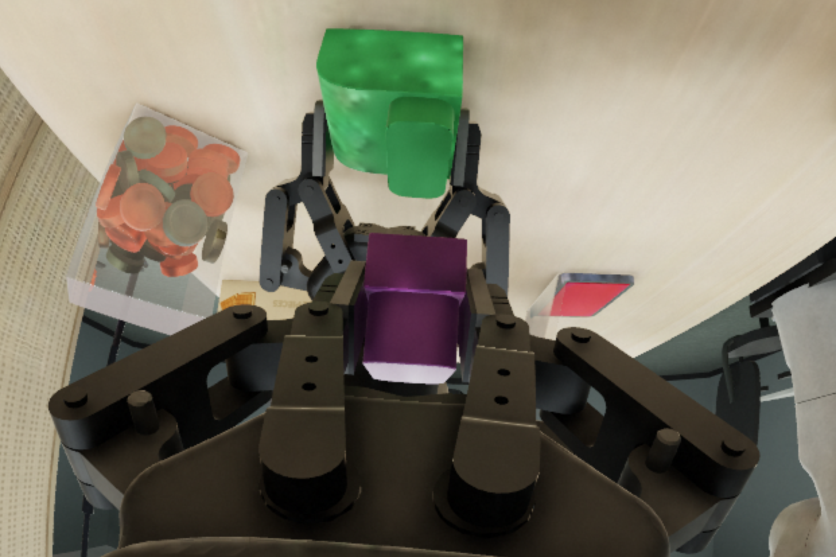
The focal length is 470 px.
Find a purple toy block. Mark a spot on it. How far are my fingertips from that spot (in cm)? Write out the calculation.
Where the fingertips would meet: pixel (414, 299), depth: about 15.3 cm
Purple toy block: pixel (399, 273), depth: about 13.9 cm
Ahead = object depth - fingertip depth = 13.9 - 15.3 = -1.4 cm
Right of the fingertips: about -0.5 cm
Down from the fingertips: about -1.0 cm
Straight-line distance = sqrt(ahead^2 + right^2 + down^2) = sqrt((-1.4)^2 + (-0.5)^2 + (-1.0)^2) = 1.8 cm
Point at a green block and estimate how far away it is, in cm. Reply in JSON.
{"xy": [391, 105], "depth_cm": 18.6}
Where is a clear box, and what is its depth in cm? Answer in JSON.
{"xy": [154, 258], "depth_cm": 22.9}
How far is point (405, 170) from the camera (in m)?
0.208
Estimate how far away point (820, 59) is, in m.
0.173
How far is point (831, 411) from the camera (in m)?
0.359
